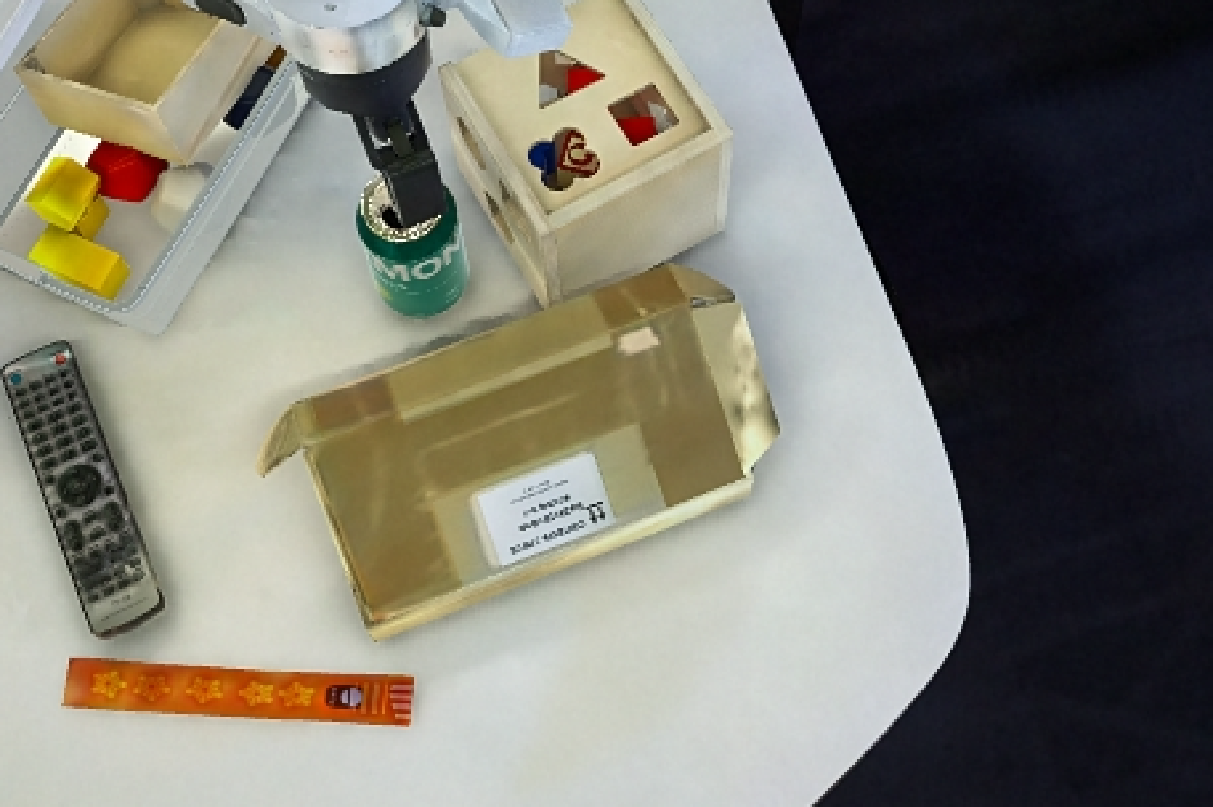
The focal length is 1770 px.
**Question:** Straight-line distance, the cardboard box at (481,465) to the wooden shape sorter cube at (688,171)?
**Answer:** 22.7 cm

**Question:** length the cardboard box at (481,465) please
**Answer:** 28.5 cm

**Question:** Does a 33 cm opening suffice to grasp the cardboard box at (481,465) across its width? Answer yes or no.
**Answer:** yes

